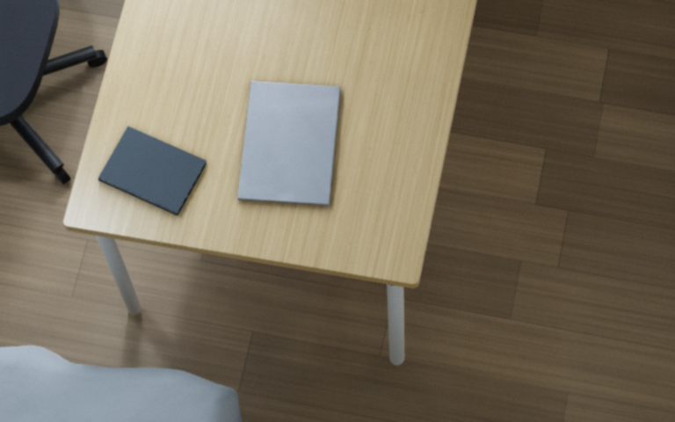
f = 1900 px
how about the laptop @ [275, 170], is it farther than 7 m from the camera
no
Quick one: depth of the notebook @ [134, 171] in m? Leave out the unit.
4.45
What depth would a depth sensor at the camera report for pixel [418, 387] in m? Leave out the unit.
5.01
